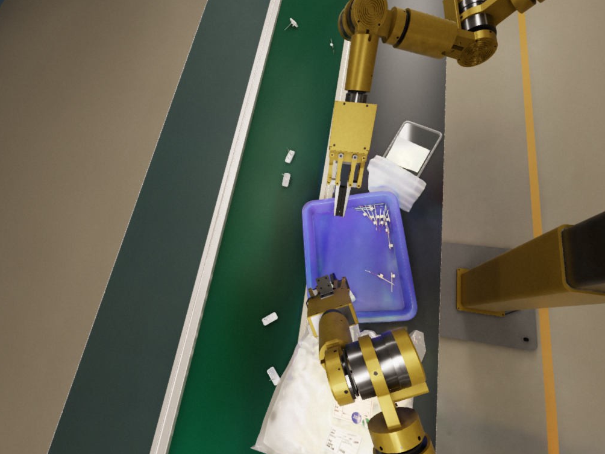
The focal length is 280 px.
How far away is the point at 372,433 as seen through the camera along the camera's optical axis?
1.024 feet

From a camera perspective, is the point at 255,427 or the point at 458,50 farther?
the point at 255,427

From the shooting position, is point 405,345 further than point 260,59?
No

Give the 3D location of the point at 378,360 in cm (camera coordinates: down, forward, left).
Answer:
(14.8, 31.2, -8.3)

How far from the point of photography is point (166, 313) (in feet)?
2.730

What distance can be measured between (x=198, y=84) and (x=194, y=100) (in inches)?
3.16

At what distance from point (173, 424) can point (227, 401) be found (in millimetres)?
152

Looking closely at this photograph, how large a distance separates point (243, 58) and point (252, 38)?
9.9cm

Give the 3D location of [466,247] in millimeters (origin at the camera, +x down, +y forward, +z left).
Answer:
(101, 1383, -801)

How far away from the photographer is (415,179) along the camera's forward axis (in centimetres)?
80.7

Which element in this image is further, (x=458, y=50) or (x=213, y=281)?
(x=213, y=281)

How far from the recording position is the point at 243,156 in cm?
97.3

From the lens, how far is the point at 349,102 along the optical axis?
54.8cm

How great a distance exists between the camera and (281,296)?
79.6 centimetres

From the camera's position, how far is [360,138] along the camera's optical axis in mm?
571

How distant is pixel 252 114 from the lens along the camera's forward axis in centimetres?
101.5

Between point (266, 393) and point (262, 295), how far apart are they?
24.8 centimetres
